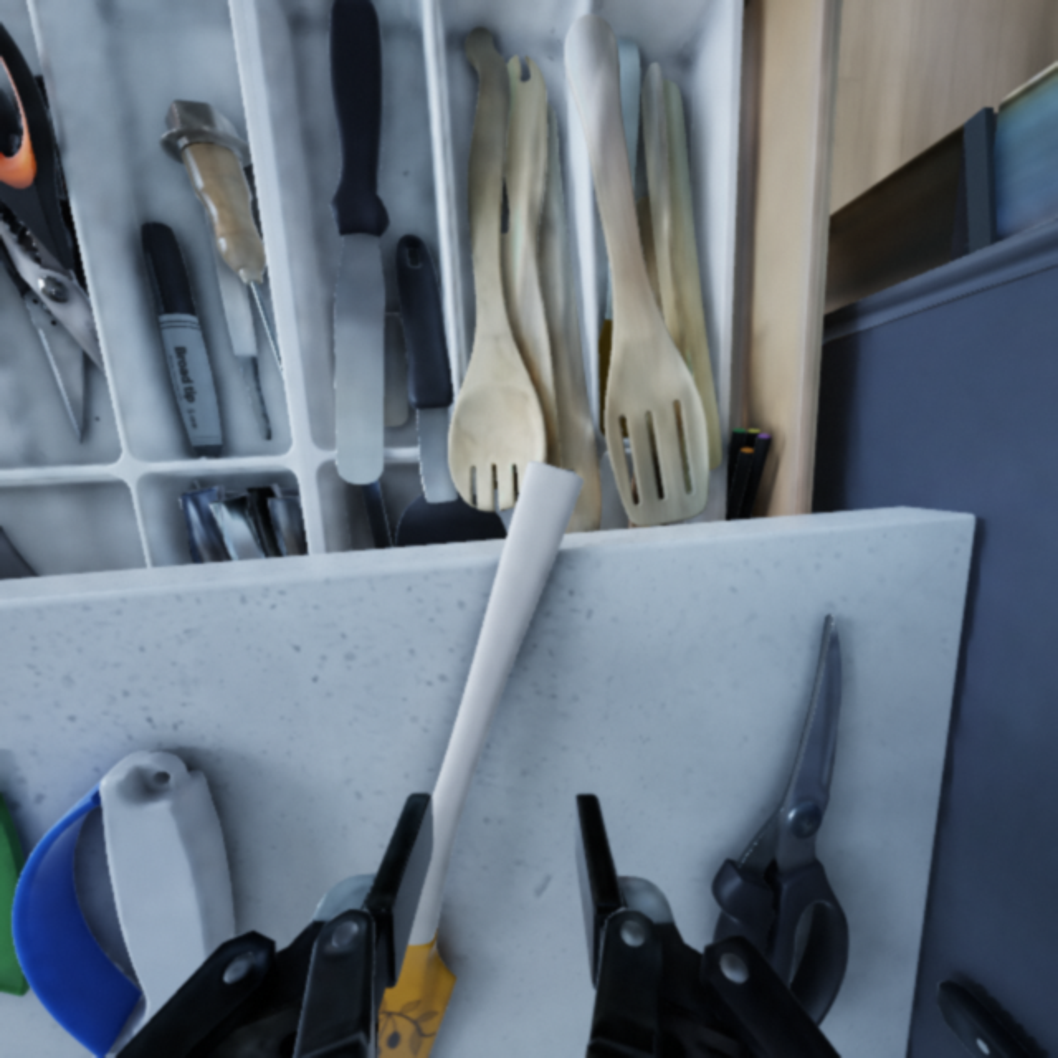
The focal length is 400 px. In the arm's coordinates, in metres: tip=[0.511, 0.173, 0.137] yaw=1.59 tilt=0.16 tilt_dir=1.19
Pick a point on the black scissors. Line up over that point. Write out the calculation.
Black scissors: pixel (752, 908)
Spot straight below the gripper: (493, 724)
Error right in the picture ~ 0.123 m
Error up in the picture ~ -0.098 m
Picture right, in the arm's axes = (cos(yaw), sin(yaw)) = (cos(1.59), sin(1.59)) = (-0.019, 1.000)
Picture up, in the arm's axes = (-sin(yaw), cos(yaw)) = (-1.000, -0.019)
Move = error right * picture right + error up * picture up = 0.123 * (-0.019, 1.000) + (-0.098) * (-1.000, -0.019) = (0.096, 0.125) m
Goal = tip + move = (0.511, 0.173) + (0.096, 0.125) = (0.607, 0.298) m
Length of the move = sqrt(0.096**2 + 0.125**2) = 0.158 m
Lined up already (within 0.02 m)? 0.158 >= 0.02, so no
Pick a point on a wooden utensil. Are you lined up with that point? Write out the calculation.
Wooden utensil: pixel (526, 318)
Spot straight below the gripper: (493, 724)
Error right in the picture ~ 0.030 m
Error up in the picture ~ 0.206 m
Picture right, in the arm's axes = (cos(yaw), sin(yaw)) = (cos(1.59), sin(1.59)) = (-0.019, 1.000)
Picture up, in the arm's axes = (-sin(yaw), cos(yaw)) = (-1.000, -0.019)
Move = error right * picture right + error up * picture up = 0.030 * (-0.019, 1.000) + 0.206 * (-1.000, -0.019) = (-0.207, 0.026) m
Goal = tip + move = (0.511, 0.173) + (-0.207, 0.026) = (0.304, 0.199) m
Length of the move = sqrt((-0.207)**2 + 0.026**2) = 0.209 m
Lined up (within 0.02 m)? 0.209 >= 0.02, so no
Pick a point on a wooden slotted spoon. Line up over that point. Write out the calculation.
Wooden slotted spoon: pixel (513, 409)
Spot straight below the gripper: (493, 724)
Error right in the picture ~ 0.020 m
Error up in the picture ~ 0.148 m
Picture right, in the arm's axes = (cos(yaw), sin(yaw)) = (cos(1.59), sin(1.59)) = (-0.019, 1.000)
Picture up, in the arm's axes = (-sin(yaw), cos(yaw)) = (-1.000, -0.019)
Move = error right * picture right + error up * picture up = 0.020 * (-0.019, 1.000) + 0.148 * (-1.000, -0.019) = (-0.148, 0.017) m
Goal = tip + move = (0.511, 0.173) + (-0.148, 0.017) = (0.363, 0.190) m
Length of the move = sqrt((-0.148)**2 + 0.017**2) = 0.149 m
Lined up already (within 0.02 m)? 0.149 >= 0.02, so no
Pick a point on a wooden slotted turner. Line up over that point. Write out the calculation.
Wooden slotted turner: pixel (648, 354)
Spot straight below the gripper: (493, 724)
Error right in the picture ~ 0.101 m
Error up in the picture ~ 0.180 m
Picture right, in the arm's axes = (cos(yaw), sin(yaw)) = (cos(1.59), sin(1.59)) = (-0.019, 1.000)
Picture up, in the arm's axes = (-sin(yaw), cos(yaw)) = (-1.000, -0.019)
Move = error right * picture right + error up * picture up = 0.101 * (-0.019, 1.000) + 0.180 * (-1.000, -0.019) = (-0.182, 0.098) m
Goal = tip + move = (0.511, 0.173) + (-0.182, 0.098) = (0.329, 0.271) m
Length of the move = sqrt((-0.182)**2 + 0.098**2) = 0.207 m
Lined up already (within 0.02 m)? 0.207 >= 0.02, so no
